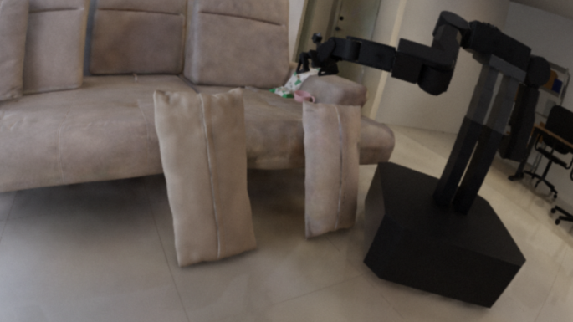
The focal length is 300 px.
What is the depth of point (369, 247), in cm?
98.9
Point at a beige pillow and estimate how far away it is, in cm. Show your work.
Pixel: (324, 180)
Opposite edges: (332, 103), (332, 230)
Size in pixels = 230 - 103 = 127 px
True size: about 47.4 cm
Depth = focal length * true size / size in pixels = 300 * 47.4 / 127 = 112.0 cm
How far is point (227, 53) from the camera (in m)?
1.423
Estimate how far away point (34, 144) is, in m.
0.673
